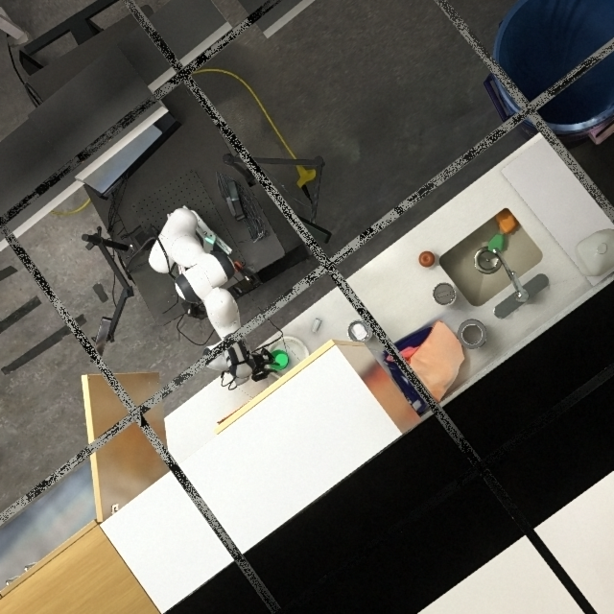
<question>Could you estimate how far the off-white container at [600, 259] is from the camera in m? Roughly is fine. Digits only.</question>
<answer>4.5</answer>
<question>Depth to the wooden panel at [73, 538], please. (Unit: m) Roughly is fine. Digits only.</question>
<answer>3.7</answer>
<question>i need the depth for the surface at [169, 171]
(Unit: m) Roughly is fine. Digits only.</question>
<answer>5.0</answer>
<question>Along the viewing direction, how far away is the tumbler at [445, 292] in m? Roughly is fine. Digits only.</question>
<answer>4.7</answer>
